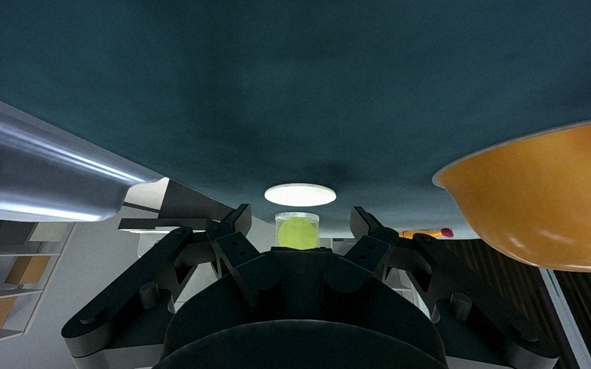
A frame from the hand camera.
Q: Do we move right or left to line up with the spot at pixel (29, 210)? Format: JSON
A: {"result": "left"}
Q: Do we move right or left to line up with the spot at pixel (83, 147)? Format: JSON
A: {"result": "left"}
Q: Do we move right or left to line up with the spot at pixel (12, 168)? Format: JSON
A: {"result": "left"}
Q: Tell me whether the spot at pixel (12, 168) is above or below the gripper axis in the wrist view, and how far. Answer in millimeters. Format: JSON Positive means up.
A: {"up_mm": 31}
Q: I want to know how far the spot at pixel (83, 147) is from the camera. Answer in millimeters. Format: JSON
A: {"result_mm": 235}
